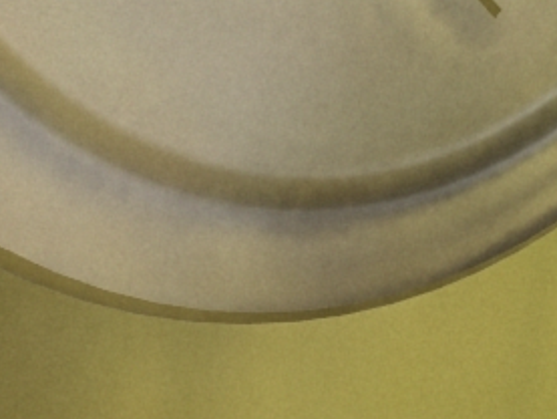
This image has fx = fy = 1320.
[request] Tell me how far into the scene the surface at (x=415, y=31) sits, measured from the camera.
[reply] ~7.7 cm
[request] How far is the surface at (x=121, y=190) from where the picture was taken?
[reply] ~7.0 cm
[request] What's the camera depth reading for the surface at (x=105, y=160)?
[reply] ~6.9 cm
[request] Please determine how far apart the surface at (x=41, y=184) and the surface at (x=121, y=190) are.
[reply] ~0.4 cm
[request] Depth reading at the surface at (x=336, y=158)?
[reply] ~7.7 cm
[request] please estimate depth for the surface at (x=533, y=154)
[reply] ~8.4 cm
